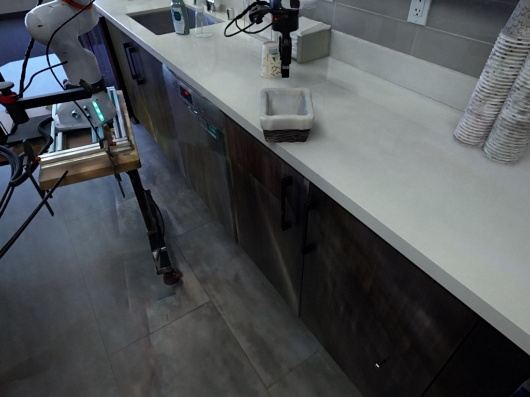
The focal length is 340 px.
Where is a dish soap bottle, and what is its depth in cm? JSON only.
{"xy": [179, 14], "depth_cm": 170.9}
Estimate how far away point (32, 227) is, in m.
1.980
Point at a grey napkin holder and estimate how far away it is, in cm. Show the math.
Pixel: (306, 47)
Edge pixels: (309, 34), (315, 60)
Size in the image = sqrt((315 - 309)**2 + (60 - 34)**2) = 27 px
Actual size ~ 11.5 cm
Distance = focal length * actual size / size in the image = 340 * 11.5 / 27 = 144.8 cm
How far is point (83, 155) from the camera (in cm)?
115.3
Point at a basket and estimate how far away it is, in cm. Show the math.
Pixel: (277, 121)
Edge pixels: (259, 115), (314, 115)
Size in the image = 314 - 259 = 55 px
Actual size ~ 15.0 cm
Distance = focal length * actual size / size in the image = 340 * 15.0 / 55 = 92.7 cm
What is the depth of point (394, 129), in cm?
103.4
